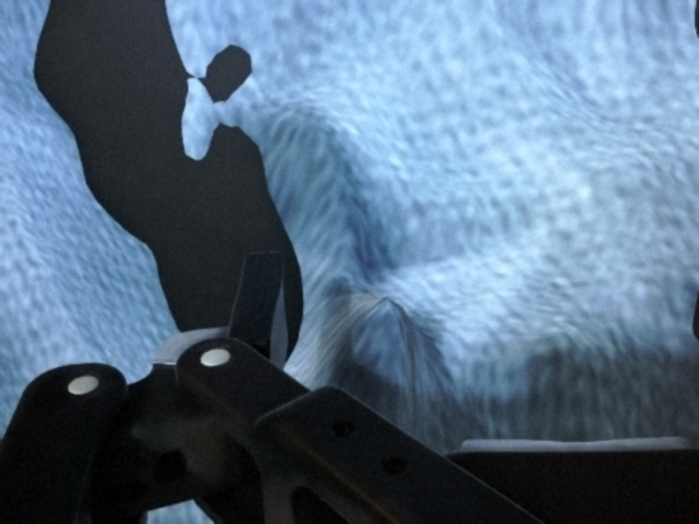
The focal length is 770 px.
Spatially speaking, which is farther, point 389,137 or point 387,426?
point 389,137

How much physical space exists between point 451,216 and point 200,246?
0.07 metres

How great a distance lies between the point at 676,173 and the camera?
0.538 ft

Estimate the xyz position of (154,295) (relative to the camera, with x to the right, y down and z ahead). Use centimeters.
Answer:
(-5.6, 1.0, 22.1)

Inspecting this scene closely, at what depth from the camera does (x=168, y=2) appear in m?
0.20

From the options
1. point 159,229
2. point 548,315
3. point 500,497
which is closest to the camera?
point 500,497

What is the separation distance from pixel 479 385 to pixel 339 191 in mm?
55

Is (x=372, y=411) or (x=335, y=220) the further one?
(x=335, y=220)

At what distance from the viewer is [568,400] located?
170 mm

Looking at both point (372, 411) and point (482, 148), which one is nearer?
point (372, 411)

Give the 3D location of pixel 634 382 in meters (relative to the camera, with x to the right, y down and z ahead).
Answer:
(0.063, 0.027, 0.171)

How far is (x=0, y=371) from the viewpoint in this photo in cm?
23.4

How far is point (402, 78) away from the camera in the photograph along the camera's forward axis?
0.595 ft

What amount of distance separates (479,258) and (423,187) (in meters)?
0.02

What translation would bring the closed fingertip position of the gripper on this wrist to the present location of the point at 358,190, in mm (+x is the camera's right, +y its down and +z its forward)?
(-27, -17, 7)

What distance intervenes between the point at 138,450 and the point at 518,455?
53 mm

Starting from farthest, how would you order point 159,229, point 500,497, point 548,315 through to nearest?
point 159,229 → point 548,315 → point 500,497

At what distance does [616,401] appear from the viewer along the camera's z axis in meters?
0.17

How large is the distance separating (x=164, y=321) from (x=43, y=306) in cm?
3.3

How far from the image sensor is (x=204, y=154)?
0.21 metres

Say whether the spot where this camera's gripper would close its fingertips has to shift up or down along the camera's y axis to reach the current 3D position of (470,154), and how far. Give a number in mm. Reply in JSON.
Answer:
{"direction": "up", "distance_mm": 25}

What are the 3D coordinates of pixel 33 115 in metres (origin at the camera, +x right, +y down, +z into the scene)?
(-0.086, -0.040, 0.210)

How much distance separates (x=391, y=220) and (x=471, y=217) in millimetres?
19

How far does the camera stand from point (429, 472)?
85 millimetres

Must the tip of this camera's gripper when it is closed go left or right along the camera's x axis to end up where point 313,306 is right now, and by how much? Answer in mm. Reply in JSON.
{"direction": "left", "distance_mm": 39}

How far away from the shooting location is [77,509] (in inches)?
3.54

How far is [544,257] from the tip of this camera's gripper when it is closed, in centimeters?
1.5
